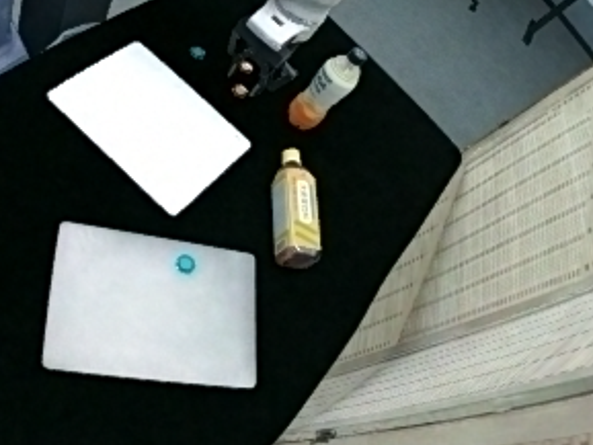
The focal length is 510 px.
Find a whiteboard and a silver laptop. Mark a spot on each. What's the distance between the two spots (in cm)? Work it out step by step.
Whiteboard: pixel (165, 132), depth ~ 81.8 cm
Silver laptop: pixel (132, 325), depth ~ 68.6 cm
Gap in the image plane ~ 30.8 cm
Depth gap = 81.8 - 68.6 = 13.2 cm
Distance = sqrt(gap in the image plane**2 + depth gap**2) = sqrt(30.8**2 + 13.2**2) = 33.5 cm
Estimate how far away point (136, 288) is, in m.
0.706
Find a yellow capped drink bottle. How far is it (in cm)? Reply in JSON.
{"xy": [296, 240], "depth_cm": 78.8}
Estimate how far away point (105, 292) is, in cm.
68.6
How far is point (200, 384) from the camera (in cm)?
70.0
